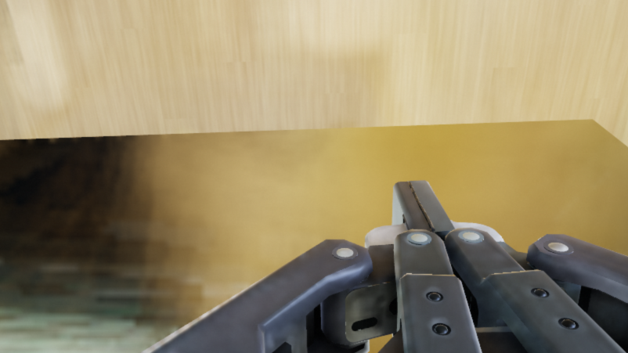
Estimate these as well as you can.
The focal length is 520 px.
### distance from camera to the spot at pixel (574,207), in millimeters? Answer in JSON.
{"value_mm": 237}

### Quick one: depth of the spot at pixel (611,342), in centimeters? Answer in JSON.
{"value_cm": 8.4}

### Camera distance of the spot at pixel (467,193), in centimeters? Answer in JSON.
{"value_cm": 24.9}

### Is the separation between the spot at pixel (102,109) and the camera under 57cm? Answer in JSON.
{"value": false}

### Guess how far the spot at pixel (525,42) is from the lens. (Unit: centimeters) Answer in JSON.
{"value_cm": 97.2}

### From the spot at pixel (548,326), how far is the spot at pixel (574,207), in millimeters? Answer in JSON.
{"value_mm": 169}

